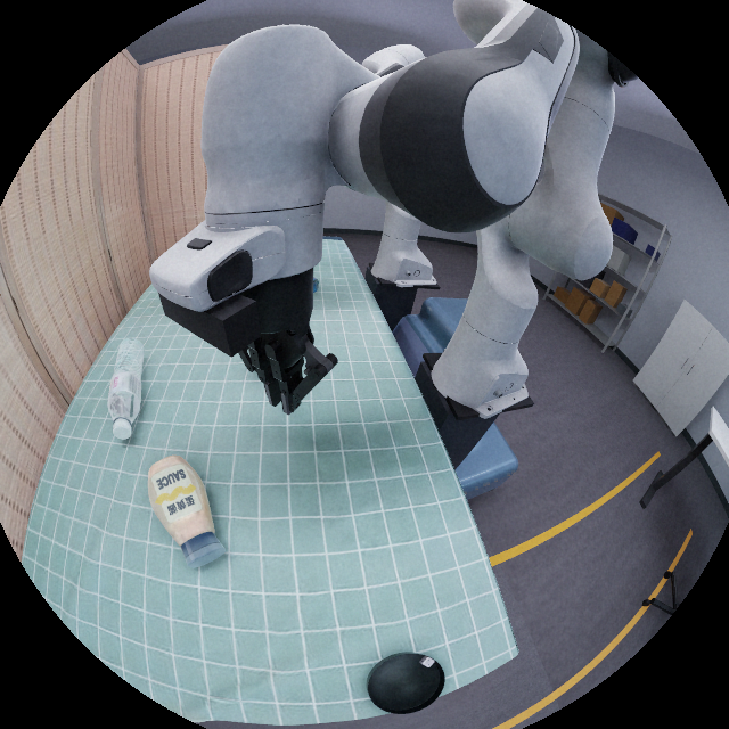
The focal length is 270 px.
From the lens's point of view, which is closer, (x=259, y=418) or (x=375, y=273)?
(x=259, y=418)

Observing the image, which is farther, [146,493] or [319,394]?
[319,394]

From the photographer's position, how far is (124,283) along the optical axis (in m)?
0.711

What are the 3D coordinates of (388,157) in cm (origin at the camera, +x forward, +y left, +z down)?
(9.0, -1.0, -8.5)

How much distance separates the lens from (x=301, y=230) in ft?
0.510

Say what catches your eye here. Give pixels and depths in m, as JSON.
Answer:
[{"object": "clear water bottle", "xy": [119, 395], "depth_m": 0.299}, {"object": "beige sauce bottle", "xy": [168, 483], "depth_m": 0.249}, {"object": "black round dice tray", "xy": [387, 670], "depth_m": 0.156}]

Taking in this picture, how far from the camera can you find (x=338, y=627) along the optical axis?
0.197 meters

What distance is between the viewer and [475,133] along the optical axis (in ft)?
0.233

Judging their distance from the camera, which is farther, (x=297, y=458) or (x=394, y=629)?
(x=297, y=458)

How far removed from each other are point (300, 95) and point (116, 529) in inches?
18.92

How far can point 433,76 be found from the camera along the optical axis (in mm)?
60

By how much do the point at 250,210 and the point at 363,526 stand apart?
339 millimetres

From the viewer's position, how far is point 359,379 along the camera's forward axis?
1.604 feet

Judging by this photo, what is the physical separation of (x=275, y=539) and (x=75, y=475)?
1.151 ft

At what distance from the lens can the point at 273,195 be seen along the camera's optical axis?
13.1cm

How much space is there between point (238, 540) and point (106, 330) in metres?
0.810

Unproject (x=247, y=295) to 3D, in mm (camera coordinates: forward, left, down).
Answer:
(175, 82, -48)

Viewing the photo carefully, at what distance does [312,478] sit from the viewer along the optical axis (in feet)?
1.103
